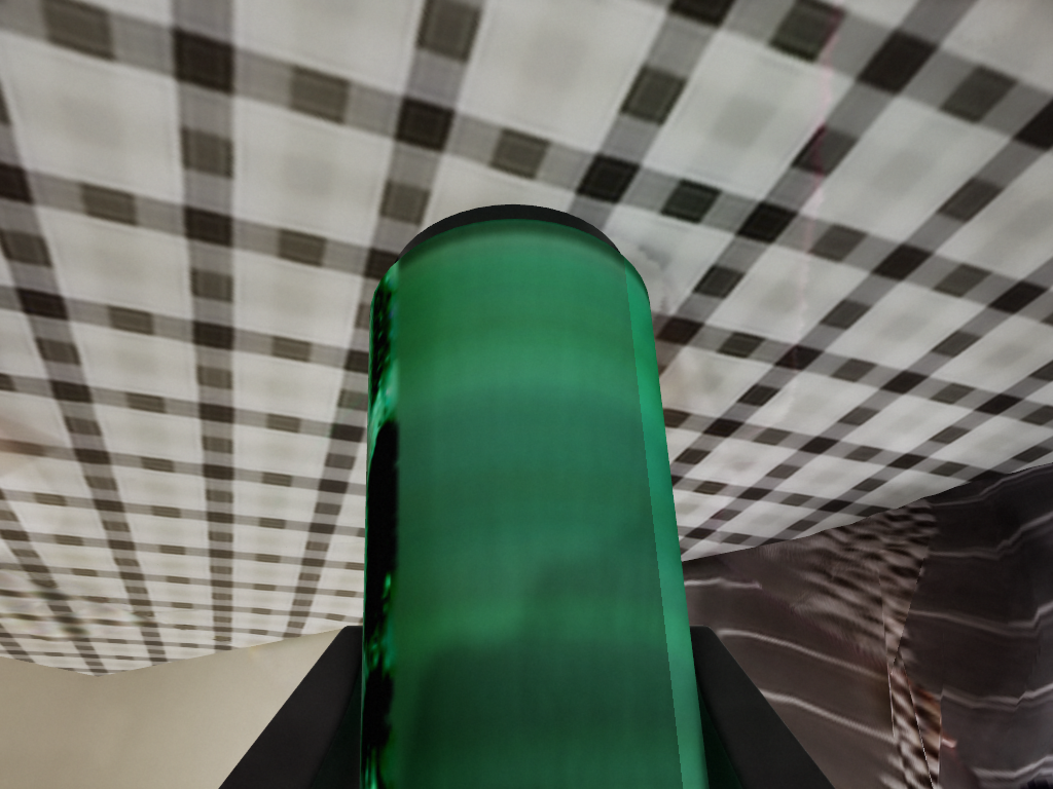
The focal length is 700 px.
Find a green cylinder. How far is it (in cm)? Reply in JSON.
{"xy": [548, 641], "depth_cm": 7.5}
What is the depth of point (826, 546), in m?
0.316
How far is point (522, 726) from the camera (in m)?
0.070
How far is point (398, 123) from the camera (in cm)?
14.0
